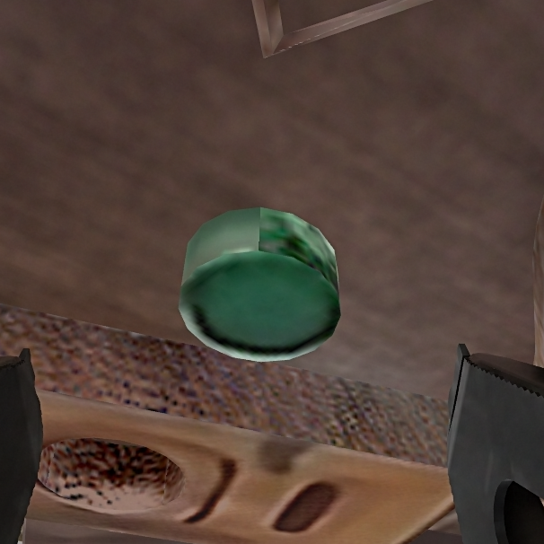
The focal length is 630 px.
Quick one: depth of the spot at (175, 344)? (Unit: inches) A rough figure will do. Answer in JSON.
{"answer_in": 5}
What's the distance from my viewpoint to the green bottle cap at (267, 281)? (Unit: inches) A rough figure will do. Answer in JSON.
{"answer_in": 4}
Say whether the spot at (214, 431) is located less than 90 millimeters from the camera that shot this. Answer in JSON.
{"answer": false}
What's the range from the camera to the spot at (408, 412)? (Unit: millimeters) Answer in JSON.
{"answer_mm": 139}
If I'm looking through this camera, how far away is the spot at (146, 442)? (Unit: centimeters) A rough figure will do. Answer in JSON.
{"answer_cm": 13}
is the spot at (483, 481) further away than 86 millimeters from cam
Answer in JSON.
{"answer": false}
